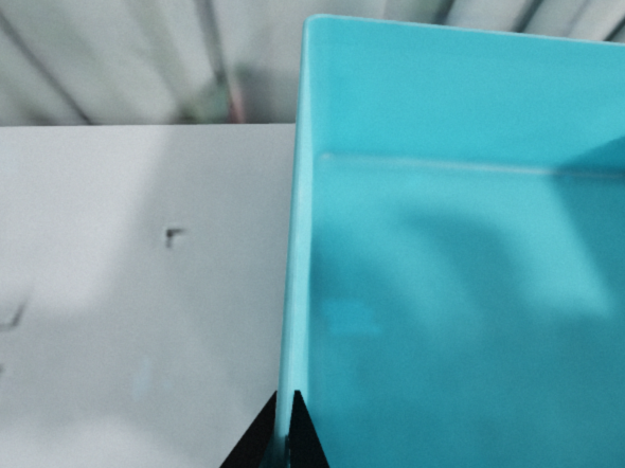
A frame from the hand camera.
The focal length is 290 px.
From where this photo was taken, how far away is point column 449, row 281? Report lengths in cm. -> 20.2 centimetres
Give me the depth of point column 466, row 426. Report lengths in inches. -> 6.3 inches
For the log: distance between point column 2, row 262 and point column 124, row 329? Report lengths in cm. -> 9.6 centimetres
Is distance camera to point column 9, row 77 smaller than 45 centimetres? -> yep
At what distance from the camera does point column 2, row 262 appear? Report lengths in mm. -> 194 millimetres
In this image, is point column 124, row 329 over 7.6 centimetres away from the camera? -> yep
